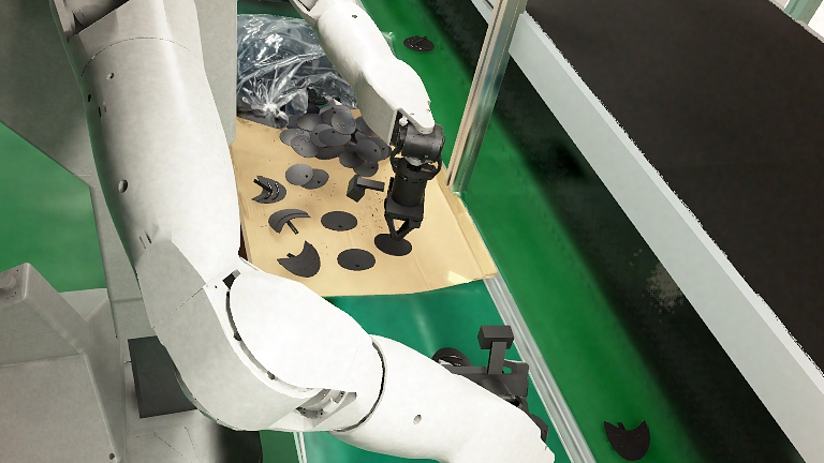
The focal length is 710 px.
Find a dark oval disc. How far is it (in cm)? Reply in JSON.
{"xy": [344, 257], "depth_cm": 131.2}
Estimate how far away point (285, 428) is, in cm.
59.3
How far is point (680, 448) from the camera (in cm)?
115.4
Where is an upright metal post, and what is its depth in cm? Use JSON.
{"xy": [464, 169], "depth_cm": 142.7}
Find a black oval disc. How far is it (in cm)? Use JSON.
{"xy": [385, 240], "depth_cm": 130.7}
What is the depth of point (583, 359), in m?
1.25
